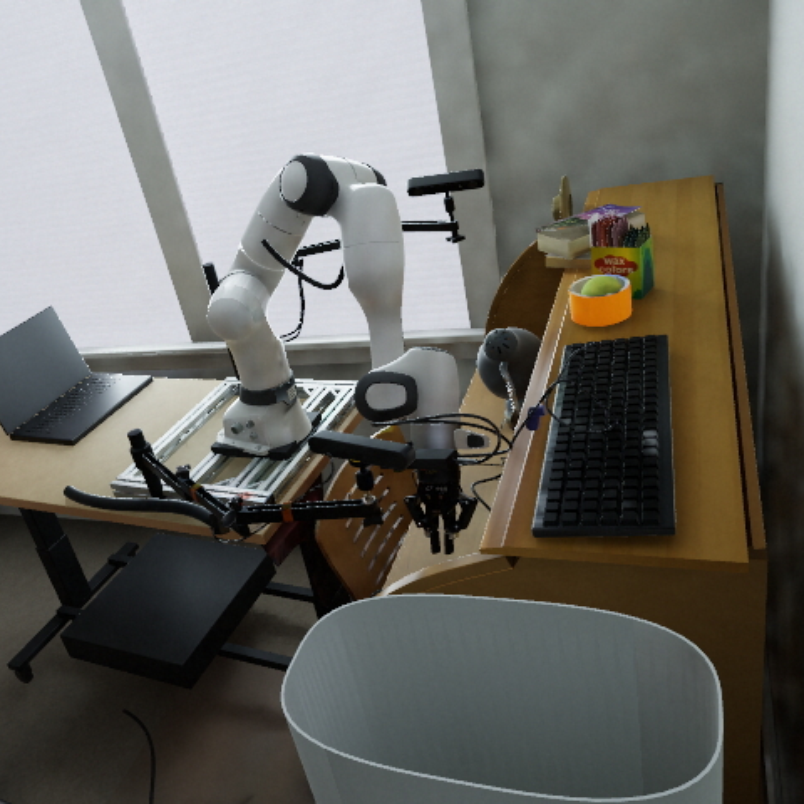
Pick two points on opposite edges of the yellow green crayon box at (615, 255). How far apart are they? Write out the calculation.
Physical size ≈ 9.3 cm
Edges: (591, 257), (652, 254)
Size in pixels = √((652 - 591)² + (257 - 254)²) = 61 px
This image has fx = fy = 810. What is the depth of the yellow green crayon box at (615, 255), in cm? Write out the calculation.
Distance = focal length · physical size / size in pixels = 810 · 9.3 / 61 = 123.5 cm
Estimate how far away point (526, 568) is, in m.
0.88
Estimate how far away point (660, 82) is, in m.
1.77
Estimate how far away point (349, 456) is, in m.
1.23
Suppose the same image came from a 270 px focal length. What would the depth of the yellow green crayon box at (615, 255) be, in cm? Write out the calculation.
Distance = focal length · physical size / size in pixels = 270 · 9.3 / 61 = 41.2 cm
